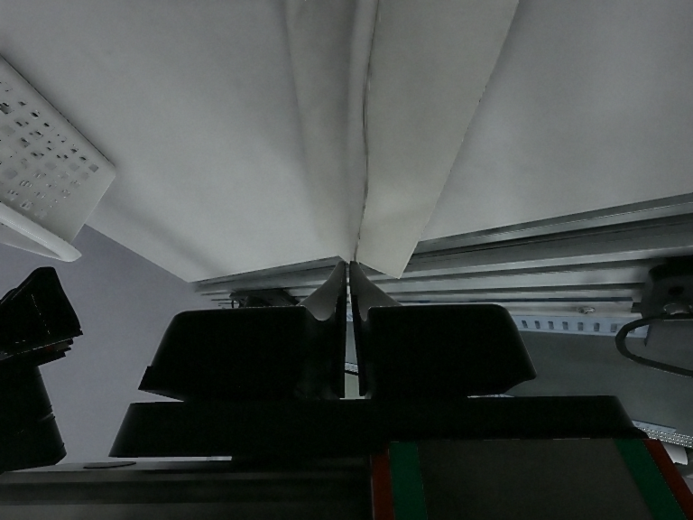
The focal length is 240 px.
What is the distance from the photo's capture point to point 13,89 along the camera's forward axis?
0.646 feet

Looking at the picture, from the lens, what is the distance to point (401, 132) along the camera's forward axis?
143mm

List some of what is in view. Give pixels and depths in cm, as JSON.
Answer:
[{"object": "large white basket", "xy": [58, 222], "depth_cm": 22.2}]

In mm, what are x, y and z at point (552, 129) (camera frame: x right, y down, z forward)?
(105, -66, 122)

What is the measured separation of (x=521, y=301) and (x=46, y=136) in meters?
0.47

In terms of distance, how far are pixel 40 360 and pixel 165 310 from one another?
40.5cm

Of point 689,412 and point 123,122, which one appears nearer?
point 123,122

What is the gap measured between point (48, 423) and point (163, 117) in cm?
34.2

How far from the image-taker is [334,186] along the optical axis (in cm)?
17.1

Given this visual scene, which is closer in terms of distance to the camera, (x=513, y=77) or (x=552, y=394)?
(x=513, y=77)

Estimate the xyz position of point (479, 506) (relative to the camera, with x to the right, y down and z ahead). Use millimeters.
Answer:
(13, 24, 23)

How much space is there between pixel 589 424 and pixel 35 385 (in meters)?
0.44

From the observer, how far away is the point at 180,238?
1.294 feet

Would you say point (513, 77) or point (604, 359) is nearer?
point (513, 77)

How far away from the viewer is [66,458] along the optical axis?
18.74 inches

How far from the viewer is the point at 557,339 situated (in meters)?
0.27

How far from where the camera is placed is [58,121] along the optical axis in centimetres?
22.4

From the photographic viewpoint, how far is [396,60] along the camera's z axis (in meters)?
0.12
